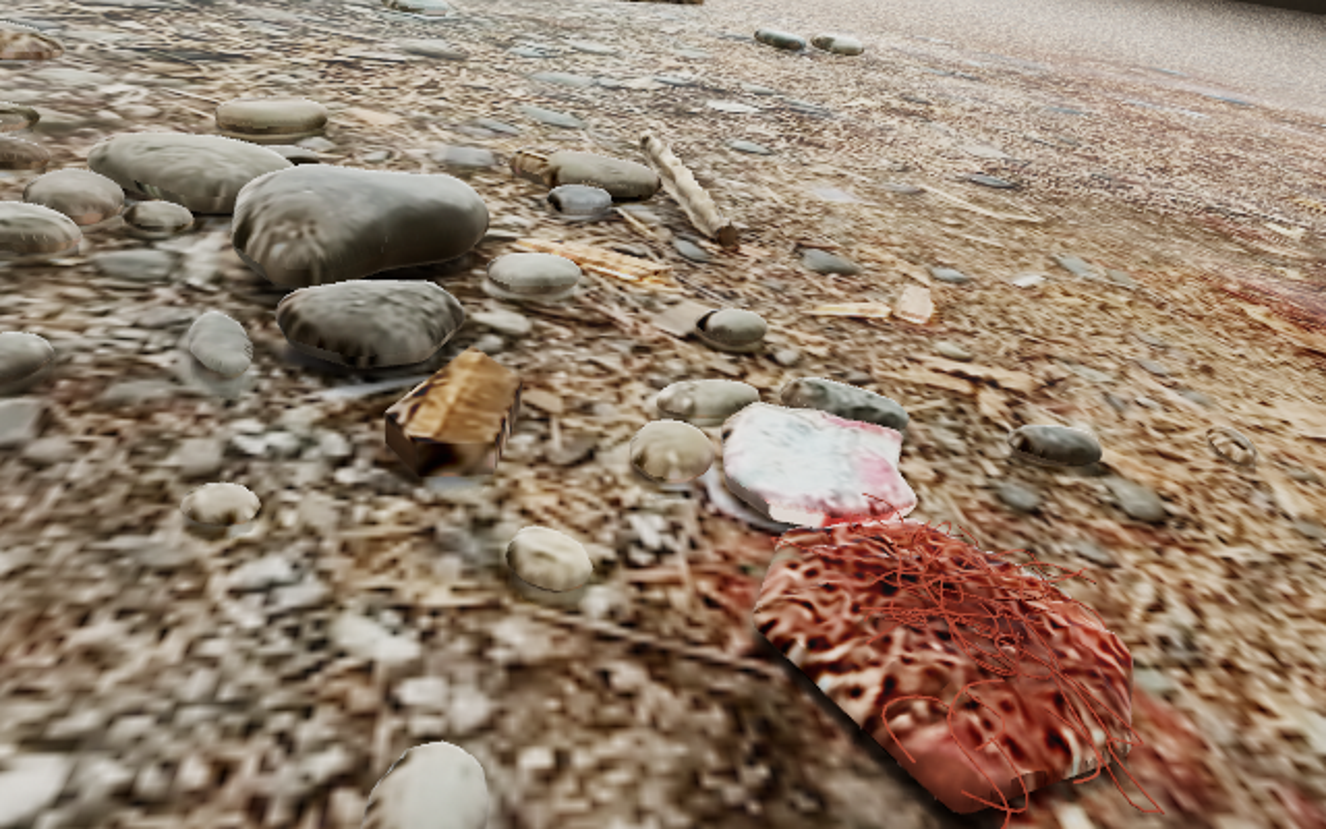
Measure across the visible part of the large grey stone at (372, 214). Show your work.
Actual size ~ 12.0 cm
Endpoints: (230, 238), (480, 197)
Size in the image = sqrt((480 - 230)**2 + (238 - 197)**2) = 253 px
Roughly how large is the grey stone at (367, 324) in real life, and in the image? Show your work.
Actual size ~ 7.2 cm
Endpoints: (277, 324), (462, 324)
Size in the image = 462 - 277 = 185 px
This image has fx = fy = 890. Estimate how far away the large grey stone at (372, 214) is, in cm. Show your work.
Depth = focal length * actual size / size in the image = 890 * 12.0 / 253 = 42.2 cm
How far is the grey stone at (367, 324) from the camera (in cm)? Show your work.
Depth = focal length * actual size / size in the image = 890 * 7.2 / 185 = 34.6 cm
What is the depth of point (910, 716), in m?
0.231
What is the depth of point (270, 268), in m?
0.384
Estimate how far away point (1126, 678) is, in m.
0.258
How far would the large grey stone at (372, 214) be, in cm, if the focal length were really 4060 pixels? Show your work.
Depth = focal length * actual size / size in the image = 4060 * 12.0 / 253 = 192.6 cm
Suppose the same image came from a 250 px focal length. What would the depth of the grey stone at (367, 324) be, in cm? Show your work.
Depth = focal length * actual size / size in the image = 250 * 7.2 / 185 = 9.7 cm
